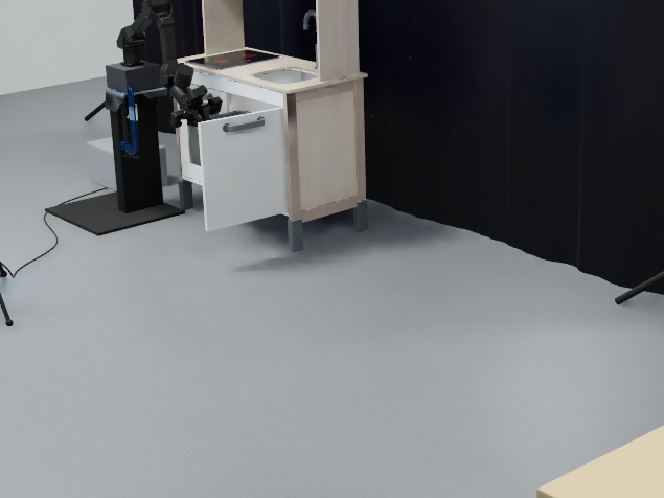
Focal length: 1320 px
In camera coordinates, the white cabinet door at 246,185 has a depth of 431 cm.
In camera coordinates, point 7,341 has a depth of 382 cm.
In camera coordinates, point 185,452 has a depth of 315 cm.
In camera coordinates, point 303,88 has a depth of 429 cm.
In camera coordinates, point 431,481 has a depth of 298 cm.
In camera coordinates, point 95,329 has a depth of 389 cm.
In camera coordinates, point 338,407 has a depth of 335 cm.
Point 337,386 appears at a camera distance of 347 cm.
